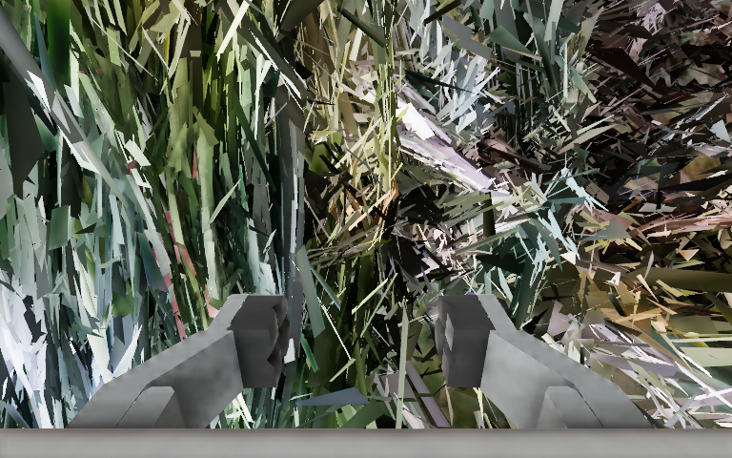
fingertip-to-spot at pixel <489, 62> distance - 35 centimeters
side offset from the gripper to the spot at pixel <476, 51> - 9 centimeters to the right
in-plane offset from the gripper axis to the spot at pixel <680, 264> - 35 centimeters to the right, then 12 centimeters down
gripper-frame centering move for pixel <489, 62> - 13 centimeters to the right, then 9 centimeters up
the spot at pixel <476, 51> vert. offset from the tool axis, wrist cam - 9 centimeters up
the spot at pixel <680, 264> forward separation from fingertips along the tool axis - 25 centimeters
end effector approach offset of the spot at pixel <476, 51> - 22 centimeters
